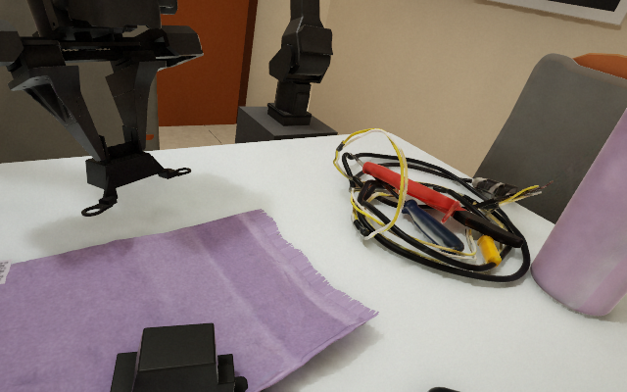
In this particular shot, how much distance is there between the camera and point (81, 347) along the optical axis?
0.767 ft

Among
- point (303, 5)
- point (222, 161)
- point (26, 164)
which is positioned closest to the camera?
point (26, 164)

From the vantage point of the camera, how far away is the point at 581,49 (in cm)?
150.9

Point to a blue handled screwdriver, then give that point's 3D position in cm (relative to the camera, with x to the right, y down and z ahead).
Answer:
(435,235), at (14.0, 4.5, 42.1)

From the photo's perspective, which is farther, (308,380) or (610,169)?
(610,169)

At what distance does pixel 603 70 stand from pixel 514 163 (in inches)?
7.87

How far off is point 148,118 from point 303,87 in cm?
58.2

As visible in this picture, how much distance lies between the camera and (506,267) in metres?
0.42

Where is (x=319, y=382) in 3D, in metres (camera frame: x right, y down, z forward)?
(0.004, 0.127, 0.250)

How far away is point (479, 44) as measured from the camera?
1.84 metres

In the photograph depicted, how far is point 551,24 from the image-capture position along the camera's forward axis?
62.26 inches

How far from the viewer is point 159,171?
1.109 feet

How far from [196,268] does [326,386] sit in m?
0.14

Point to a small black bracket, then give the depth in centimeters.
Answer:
[126, 168], 31.2 centimeters

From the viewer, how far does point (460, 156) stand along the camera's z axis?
200.8 centimetres

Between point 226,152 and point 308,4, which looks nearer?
point 226,152

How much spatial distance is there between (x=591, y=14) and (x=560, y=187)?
1253mm

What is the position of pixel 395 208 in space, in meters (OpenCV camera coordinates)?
(0.108, 0.016, 0.484)

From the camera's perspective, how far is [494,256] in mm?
399
